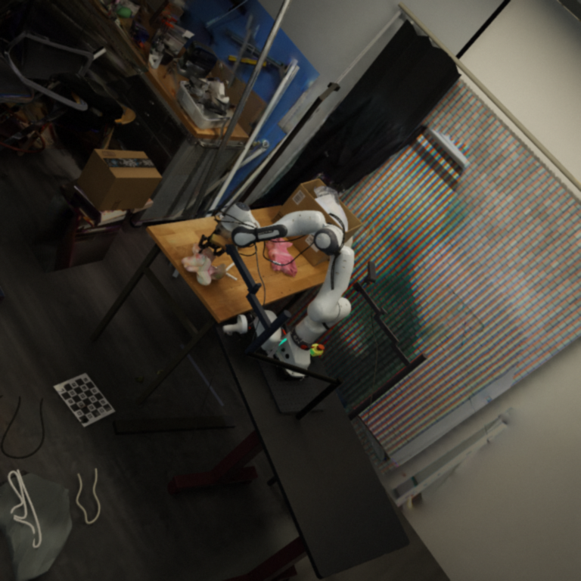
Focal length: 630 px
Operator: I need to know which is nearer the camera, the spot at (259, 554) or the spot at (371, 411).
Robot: The spot at (259, 554)
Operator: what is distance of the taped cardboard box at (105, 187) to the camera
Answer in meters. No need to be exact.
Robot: 3.3 m
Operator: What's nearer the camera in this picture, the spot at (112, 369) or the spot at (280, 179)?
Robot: The spot at (112, 369)
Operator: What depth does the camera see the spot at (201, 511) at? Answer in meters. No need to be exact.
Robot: 3.2 m
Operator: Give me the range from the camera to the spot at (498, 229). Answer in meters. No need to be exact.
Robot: 3.6 m
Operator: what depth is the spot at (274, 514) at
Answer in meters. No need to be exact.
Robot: 3.5 m
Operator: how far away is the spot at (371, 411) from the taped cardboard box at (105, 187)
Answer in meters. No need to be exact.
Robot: 2.2 m
